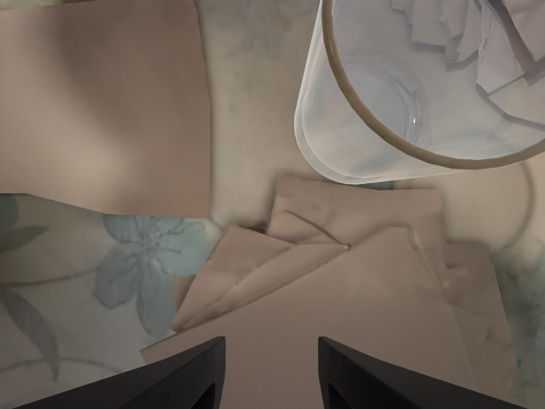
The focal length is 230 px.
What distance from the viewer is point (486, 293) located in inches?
6.19

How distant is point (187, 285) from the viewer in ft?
0.501

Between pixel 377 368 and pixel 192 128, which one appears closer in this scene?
pixel 377 368

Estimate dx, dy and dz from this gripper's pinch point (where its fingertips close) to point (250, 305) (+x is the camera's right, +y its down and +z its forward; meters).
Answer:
(-0.014, 0.010, 0.063)

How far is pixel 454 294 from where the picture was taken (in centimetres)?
15.6

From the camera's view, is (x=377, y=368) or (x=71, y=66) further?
(x=71, y=66)

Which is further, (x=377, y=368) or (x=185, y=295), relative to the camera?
(x=185, y=295)

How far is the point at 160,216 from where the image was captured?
0.496 feet

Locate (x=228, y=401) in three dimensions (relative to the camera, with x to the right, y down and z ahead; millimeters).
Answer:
(-28, 127, 145)

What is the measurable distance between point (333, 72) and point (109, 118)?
153mm

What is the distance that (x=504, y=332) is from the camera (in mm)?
158

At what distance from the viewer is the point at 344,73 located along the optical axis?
62mm

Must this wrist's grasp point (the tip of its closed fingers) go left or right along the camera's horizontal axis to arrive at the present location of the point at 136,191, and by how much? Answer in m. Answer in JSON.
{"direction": "left", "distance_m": 0.090}

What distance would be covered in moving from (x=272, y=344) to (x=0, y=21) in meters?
0.275

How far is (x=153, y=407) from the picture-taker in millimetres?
35

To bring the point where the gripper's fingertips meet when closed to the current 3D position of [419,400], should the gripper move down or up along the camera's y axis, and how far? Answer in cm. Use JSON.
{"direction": "up", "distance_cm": 2.8}

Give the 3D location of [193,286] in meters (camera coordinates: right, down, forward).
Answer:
(-0.052, 0.055, 0.150)

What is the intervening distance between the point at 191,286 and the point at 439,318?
0.165m

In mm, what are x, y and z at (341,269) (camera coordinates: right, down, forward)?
(45, 42, 147)

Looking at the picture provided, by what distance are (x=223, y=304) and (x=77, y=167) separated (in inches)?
5.21

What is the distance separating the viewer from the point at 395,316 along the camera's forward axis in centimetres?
14.8

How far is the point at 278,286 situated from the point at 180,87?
0.479 feet

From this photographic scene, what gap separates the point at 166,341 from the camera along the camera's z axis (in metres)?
0.146

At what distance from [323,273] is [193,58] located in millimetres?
166

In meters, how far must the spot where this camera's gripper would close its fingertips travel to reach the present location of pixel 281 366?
0.081
